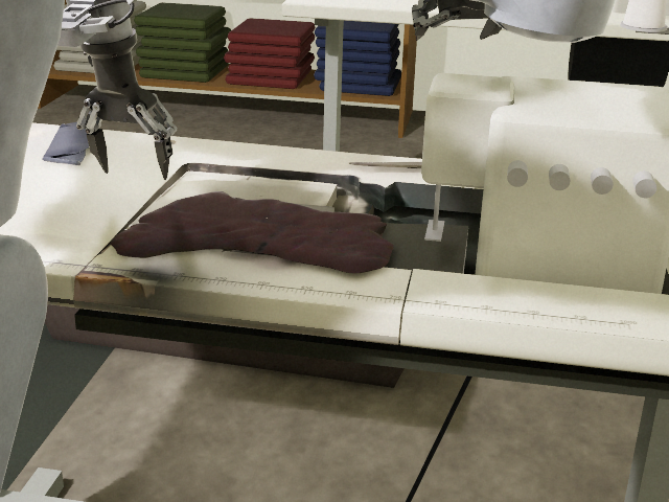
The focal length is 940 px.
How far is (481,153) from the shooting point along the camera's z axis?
1088 mm

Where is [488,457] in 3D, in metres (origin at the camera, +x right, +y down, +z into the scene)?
(0.330, 0.441, 2.016)

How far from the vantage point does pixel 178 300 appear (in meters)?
1.049

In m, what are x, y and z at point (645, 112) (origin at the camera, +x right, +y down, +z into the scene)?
(0.347, -0.154, 1.051)

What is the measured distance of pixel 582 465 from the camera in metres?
1.999

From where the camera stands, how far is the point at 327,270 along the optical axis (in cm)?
110.1

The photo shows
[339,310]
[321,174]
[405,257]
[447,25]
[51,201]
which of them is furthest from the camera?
[447,25]

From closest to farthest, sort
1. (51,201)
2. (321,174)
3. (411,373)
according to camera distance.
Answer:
(51,201) < (321,174) < (411,373)

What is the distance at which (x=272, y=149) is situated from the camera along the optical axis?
1482mm

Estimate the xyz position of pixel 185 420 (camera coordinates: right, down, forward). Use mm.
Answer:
(-333, 379, 2106)

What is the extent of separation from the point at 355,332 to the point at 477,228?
1.321 ft

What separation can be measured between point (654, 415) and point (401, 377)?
1.070 meters

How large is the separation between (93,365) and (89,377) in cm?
5.1

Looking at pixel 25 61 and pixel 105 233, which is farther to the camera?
pixel 105 233

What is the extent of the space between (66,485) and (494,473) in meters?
0.877

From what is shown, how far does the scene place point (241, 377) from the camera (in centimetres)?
227.4

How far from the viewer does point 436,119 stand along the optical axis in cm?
108.0

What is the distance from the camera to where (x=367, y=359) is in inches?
41.51

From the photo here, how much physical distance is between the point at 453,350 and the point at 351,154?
0.536 metres

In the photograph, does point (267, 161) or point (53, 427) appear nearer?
point (267, 161)

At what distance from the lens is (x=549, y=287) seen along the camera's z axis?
3.529 feet

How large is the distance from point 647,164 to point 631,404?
1327 mm

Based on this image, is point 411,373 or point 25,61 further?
point 411,373
